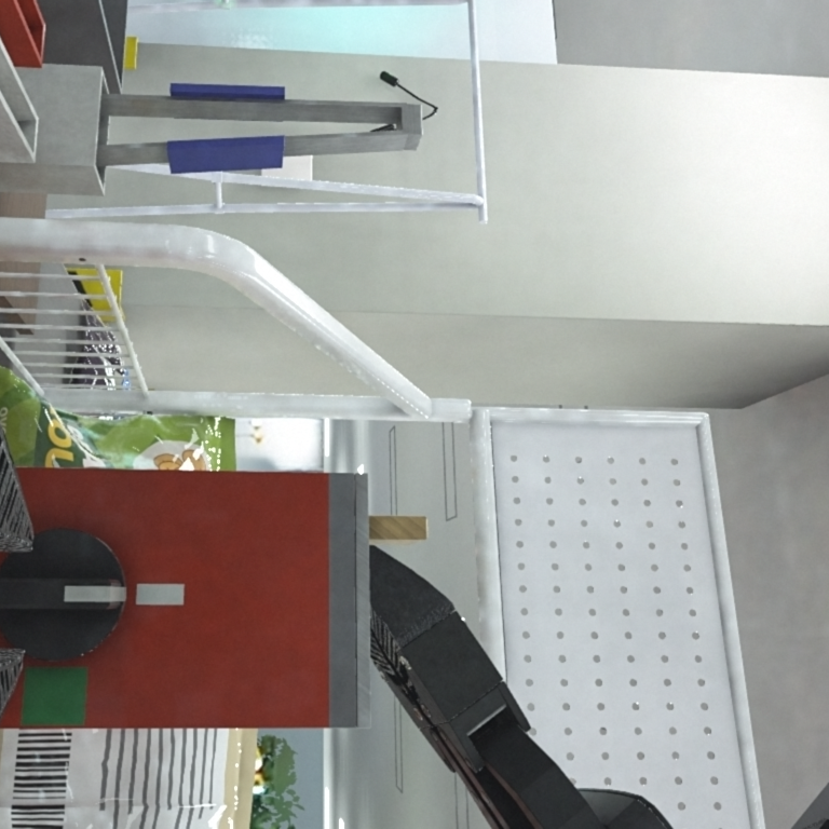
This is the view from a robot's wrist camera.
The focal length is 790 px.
gripper translation to the snack rack at (0, 241) (cm): 6.7 left; 14.9 up; 10.2 forward
tool-frame planar end effector move to the spot at (2, 211) (cm): 13.4 left; 23.0 up
the spot at (14, 803) range from camera (cm): 41.3
remaining stroke from the gripper tips to the spot at (99, 731) (cm): 25.4
EE vertical move in image to aim at the spot at (99, 731): down
axial distance tip to the spot at (2, 211) (cm): 22.4
